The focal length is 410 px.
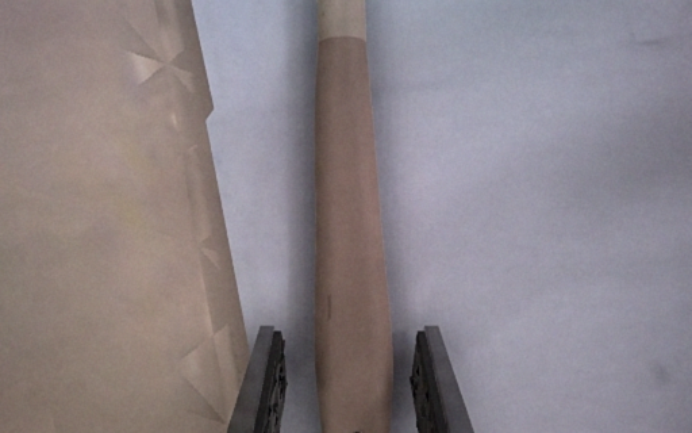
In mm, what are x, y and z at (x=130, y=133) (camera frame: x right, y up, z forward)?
(-77, 30, 149)

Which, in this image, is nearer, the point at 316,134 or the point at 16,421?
the point at 316,134

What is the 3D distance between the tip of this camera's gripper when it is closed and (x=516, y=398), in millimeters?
55

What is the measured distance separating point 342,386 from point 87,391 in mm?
101

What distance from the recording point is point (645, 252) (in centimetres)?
12.8

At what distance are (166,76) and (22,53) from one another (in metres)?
0.052

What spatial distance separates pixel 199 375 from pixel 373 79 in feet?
0.390

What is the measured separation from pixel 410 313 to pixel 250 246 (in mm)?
53

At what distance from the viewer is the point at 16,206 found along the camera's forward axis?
0.149 meters

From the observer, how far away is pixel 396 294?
0.421 ft

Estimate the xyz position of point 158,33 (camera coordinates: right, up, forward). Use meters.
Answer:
(-0.067, 0.066, 0.149)

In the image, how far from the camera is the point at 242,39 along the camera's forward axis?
12.8 centimetres

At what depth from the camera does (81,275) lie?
14.9 cm

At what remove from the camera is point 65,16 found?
0.149 m

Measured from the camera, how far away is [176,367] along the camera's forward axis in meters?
0.150

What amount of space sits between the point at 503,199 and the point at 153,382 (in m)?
0.137

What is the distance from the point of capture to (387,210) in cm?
12.8

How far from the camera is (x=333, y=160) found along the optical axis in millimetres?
110

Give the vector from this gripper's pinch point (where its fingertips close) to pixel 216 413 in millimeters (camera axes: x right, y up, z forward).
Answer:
(-48, -30, 27)

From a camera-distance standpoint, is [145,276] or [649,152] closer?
[649,152]

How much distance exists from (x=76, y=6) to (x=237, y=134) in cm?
8.3

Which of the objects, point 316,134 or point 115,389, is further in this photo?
point 115,389

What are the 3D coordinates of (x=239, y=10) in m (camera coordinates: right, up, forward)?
(-0.033, 0.063, 0.128)

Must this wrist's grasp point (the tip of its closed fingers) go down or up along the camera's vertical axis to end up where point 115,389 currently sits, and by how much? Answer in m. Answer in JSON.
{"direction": "down", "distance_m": 0.021}

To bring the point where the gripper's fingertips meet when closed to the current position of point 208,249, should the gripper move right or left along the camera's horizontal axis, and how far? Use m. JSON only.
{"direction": "left", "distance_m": 0.050}
